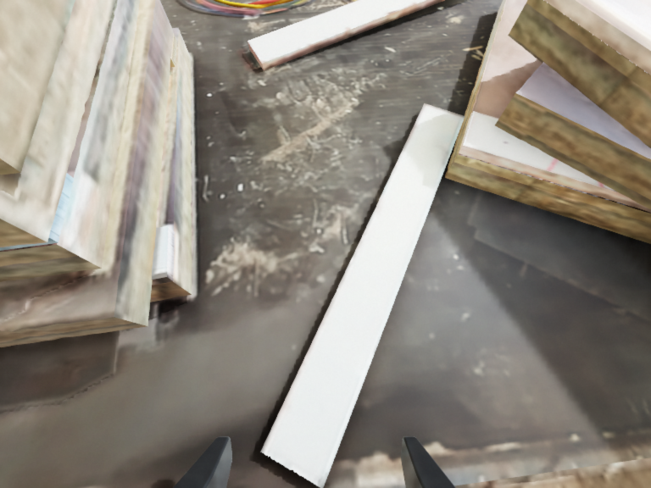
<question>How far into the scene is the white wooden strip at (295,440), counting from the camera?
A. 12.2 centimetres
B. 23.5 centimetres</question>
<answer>A. 12.2 centimetres</answer>
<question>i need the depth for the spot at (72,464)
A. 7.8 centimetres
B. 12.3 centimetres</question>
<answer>B. 12.3 centimetres</answer>
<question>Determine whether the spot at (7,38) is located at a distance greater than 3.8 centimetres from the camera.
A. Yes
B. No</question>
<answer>A. Yes</answer>
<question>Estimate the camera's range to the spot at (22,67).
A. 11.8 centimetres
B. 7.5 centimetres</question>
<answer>B. 7.5 centimetres</answer>
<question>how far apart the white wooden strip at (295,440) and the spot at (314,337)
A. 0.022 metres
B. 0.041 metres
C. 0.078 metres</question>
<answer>B. 0.041 metres</answer>
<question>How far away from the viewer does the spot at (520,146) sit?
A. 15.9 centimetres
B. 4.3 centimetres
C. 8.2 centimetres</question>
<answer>A. 15.9 centimetres</answer>
